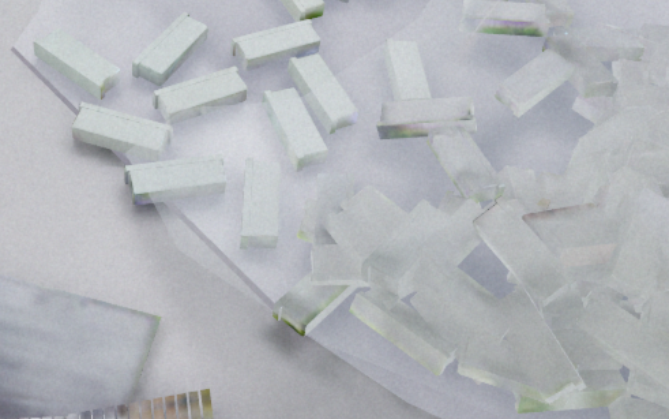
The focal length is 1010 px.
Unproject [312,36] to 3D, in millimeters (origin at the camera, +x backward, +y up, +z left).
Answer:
(-252, 44, 6)

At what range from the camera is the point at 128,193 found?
22.0cm

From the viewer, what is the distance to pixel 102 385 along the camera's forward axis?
0.19 metres

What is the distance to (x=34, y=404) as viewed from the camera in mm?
185

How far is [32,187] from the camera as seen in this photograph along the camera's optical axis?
0.22m

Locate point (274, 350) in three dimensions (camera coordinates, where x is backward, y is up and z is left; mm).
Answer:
(-203, -28, 12)

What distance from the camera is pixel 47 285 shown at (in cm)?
20.3

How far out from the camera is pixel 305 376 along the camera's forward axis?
0.20 meters

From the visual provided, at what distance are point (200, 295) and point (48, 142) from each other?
0.05m

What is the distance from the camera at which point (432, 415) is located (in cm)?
20.0

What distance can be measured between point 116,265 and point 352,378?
0.05 meters

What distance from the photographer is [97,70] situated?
0.23m

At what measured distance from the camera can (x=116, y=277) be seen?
0.21 meters

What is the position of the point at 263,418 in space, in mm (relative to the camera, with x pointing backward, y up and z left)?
(-193, -39, 14)
